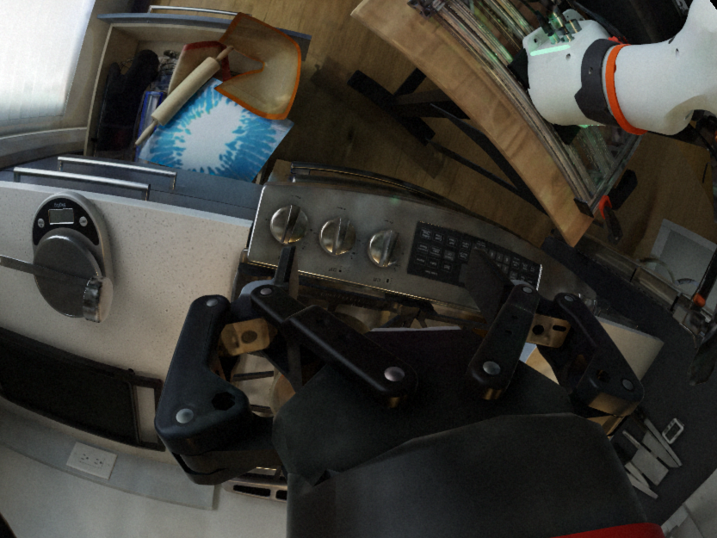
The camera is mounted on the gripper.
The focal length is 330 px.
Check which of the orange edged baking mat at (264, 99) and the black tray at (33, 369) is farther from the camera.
The orange edged baking mat

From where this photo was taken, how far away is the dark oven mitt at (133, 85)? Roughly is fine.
77 cm

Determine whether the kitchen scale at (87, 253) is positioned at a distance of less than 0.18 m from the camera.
No

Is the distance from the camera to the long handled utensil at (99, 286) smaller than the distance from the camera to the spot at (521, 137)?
Yes

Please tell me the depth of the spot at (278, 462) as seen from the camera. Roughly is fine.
7 cm

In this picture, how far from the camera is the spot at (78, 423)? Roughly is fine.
50 cm

